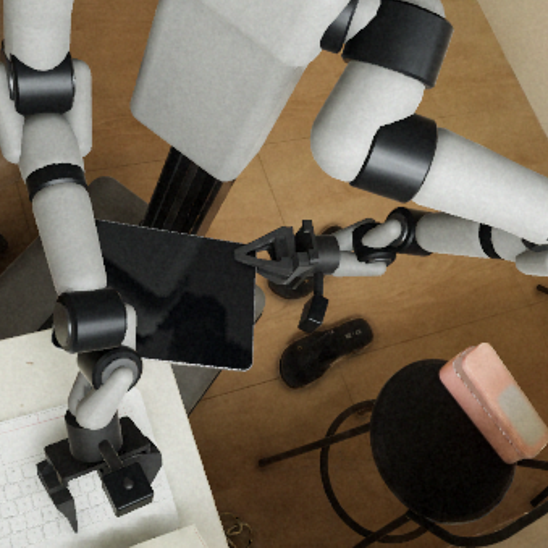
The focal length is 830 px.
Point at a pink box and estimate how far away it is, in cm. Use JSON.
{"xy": [510, 424], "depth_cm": 144.6}
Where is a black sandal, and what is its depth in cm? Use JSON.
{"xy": [332, 343], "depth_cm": 203.6}
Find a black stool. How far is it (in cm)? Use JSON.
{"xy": [466, 466], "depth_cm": 146.8}
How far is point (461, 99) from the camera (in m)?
2.554
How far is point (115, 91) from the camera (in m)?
2.153
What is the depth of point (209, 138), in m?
1.013
